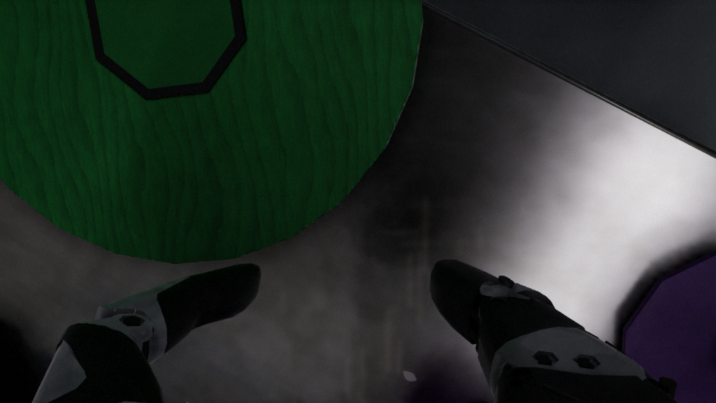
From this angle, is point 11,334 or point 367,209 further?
point 11,334

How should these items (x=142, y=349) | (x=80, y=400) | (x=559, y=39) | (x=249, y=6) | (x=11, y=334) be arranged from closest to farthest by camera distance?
(x=80, y=400)
(x=142, y=349)
(x=249, y=6)
(x=11, y=334)
(x=559, y=39)

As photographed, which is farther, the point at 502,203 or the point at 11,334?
the point at 11,334

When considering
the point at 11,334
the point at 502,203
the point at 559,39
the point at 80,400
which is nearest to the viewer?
the point at 80,400

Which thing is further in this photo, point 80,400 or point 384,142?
point 384,142

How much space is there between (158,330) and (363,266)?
0.10 metres

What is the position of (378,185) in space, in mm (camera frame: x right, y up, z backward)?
(6, 5, -208)

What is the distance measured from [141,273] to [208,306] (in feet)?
0.32

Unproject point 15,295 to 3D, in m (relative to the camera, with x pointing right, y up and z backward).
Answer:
(-0.122, -0.034, -0.239)

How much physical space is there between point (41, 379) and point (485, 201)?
17.4 cm

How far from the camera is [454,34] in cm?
19.3

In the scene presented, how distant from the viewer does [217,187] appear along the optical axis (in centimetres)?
19.1

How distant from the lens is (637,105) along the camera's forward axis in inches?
35.38

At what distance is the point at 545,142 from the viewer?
0.20 metres

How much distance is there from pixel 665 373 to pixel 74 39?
0.649 feet

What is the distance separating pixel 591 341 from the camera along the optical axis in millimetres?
119

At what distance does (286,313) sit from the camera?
0.23 m

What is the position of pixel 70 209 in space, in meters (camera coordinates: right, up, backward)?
(-0.085, -0.002, -0.197)

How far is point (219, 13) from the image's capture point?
182 millimetres

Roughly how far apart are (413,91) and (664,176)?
77mm

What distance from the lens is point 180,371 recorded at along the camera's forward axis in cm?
23.7

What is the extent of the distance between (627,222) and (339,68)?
97 millimetres

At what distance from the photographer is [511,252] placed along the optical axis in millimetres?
207
